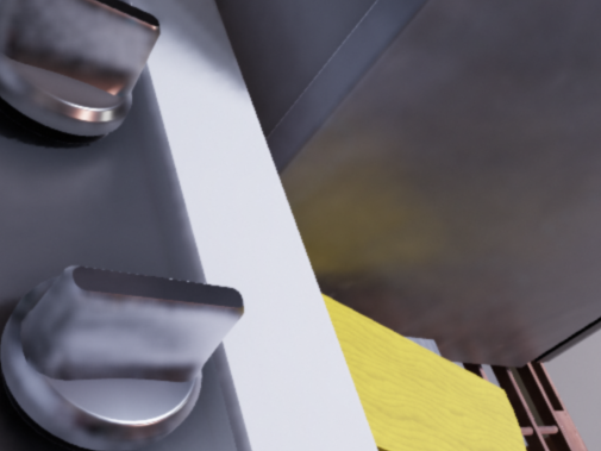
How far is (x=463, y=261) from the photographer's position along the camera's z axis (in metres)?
0.406

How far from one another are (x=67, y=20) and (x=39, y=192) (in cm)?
3.8

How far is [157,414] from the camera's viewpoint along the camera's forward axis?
4.49 inches

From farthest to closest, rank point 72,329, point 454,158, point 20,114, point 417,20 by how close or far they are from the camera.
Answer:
point 454,158 → point 417,20 → point 20,114 → point 72,329

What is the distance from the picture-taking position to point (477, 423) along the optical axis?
378 mm

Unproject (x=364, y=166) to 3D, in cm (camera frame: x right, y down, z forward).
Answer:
(3.1, -2.7, 30.6)

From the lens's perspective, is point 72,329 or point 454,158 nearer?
point 72,329

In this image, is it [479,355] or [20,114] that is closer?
[20,114]

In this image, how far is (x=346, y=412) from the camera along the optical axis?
185mm

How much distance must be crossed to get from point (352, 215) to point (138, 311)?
9.26 inches

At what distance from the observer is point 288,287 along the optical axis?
0.679 ft

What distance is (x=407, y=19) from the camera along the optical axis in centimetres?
24.9

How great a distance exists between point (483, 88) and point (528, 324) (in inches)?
11.96

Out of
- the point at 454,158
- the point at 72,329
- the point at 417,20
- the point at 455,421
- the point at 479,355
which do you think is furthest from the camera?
the point at 479,355

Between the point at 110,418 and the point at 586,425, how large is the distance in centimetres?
185.1

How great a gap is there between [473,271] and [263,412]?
286 millimetres

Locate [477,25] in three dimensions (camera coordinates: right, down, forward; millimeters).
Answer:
(70, -77, 259)

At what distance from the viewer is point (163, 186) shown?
17.5 centimetres

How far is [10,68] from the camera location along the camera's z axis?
0.153 meters

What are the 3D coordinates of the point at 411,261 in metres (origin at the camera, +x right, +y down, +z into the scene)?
(0.068, 0.022, 0.387)

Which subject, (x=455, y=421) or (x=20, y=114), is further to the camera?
(x=455, y=421)

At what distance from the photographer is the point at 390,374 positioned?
1.173 feet

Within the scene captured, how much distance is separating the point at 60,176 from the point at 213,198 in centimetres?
6.2
